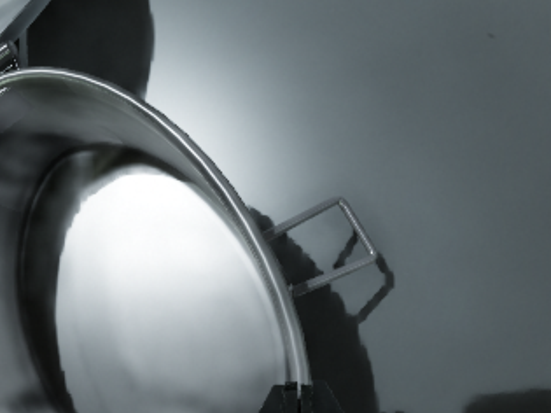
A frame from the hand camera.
**What side-to-side motion aligns the claw with the spot at x=14, y=331?
A: 5 inches right
B: 5 inches left**
B

**From where the fingers are now, what move reaches the spot at x=399, y=179? Give all three directions.
A: 2 inches right; 1 inch up; 4 inches forward
B: 2 inches left; 1 inch up; 4 inches forward**
A

**Relative to the hand, does the open metal container at x=88, y=233 fall on the left or right?
A: left
B: right**
A

**How much more must the gripper move forward for its fingers to be level with the open metal container at x=88, y=233?
A: 3 inches
B: 9 inches
C: 6 inches
D: 2 inches**
A

